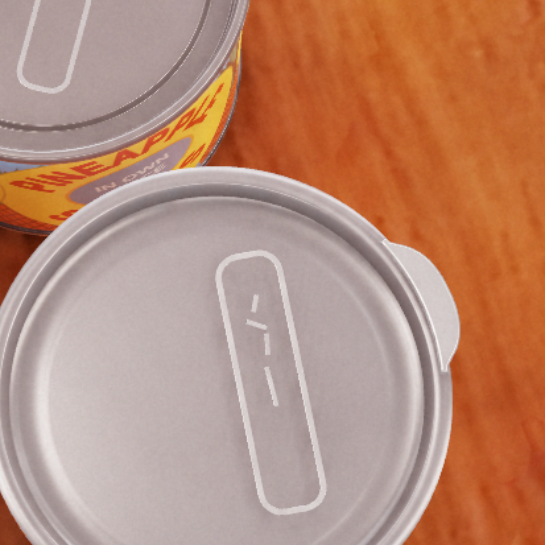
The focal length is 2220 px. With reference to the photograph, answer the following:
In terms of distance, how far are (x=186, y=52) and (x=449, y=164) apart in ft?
0.232

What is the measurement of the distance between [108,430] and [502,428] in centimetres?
10.4

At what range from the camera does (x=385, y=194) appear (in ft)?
1.349

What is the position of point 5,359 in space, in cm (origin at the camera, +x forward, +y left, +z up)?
(32.1, 3.9, -1.3)

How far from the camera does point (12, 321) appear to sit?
1.057 feet

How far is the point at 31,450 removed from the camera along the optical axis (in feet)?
1.058

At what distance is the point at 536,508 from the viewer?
0.400 meters

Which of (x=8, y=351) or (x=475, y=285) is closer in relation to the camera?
(x=8, y=351)

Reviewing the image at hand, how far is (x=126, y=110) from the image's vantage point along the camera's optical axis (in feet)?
1.182

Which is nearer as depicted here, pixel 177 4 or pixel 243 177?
pixel 243 177

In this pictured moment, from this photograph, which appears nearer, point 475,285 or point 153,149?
point 153,149

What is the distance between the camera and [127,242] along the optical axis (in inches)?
12.97

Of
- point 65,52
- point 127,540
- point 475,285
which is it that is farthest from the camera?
point 475,285

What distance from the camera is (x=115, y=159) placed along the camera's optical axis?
1.191ft

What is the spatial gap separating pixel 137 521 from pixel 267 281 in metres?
0.040

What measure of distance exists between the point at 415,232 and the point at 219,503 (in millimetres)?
103

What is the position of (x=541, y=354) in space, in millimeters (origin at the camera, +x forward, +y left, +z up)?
(406, -49, -15)

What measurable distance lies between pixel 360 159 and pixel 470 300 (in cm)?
3.3

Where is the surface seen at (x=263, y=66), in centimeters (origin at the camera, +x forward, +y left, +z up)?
(41.5, 0.2, 3.9)

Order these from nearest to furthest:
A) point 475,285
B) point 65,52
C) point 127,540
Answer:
point 127,540, point 65,52, point 475,285

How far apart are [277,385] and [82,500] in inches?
1.30

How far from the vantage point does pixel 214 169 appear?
328 millimetres

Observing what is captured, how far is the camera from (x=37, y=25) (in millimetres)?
362
